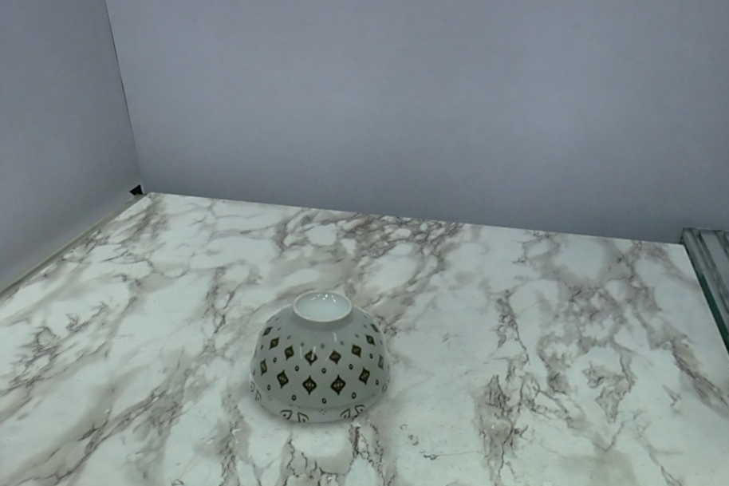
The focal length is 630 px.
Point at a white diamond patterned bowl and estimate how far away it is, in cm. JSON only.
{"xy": [339, 345], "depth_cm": 48.2}
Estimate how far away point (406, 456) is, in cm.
46.0
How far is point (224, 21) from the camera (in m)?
0.78
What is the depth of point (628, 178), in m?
0.79
